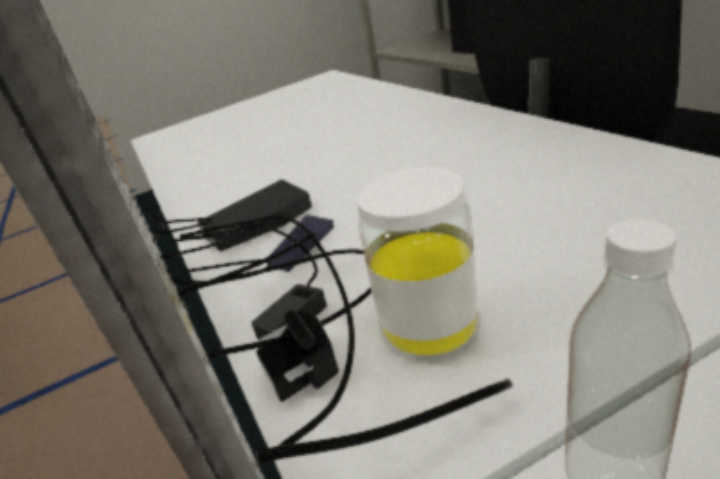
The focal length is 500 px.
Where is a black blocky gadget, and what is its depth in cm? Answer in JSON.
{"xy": [315, 344], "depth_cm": 50.1}
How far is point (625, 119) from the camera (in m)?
0.90
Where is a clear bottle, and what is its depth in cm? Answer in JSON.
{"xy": [630, 425], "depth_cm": 29.7}
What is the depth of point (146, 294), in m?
0.20
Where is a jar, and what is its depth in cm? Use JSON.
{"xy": [409, 285], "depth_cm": 45.3}
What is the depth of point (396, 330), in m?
0.49
